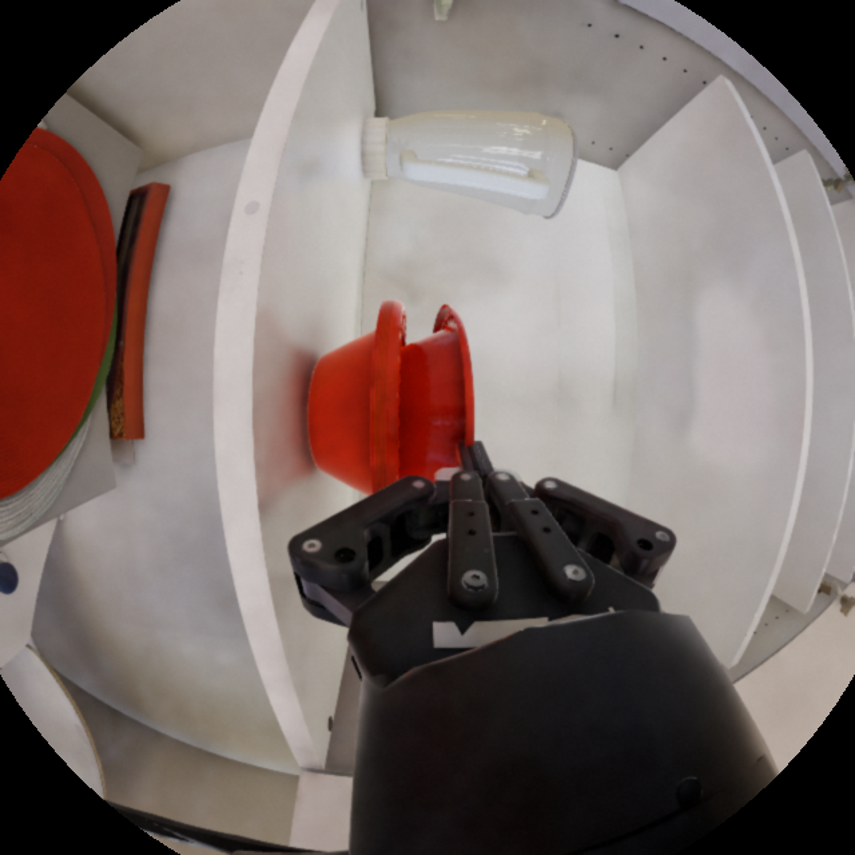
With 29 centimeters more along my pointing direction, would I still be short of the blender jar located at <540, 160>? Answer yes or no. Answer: no
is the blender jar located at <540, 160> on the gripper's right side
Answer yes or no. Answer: yes
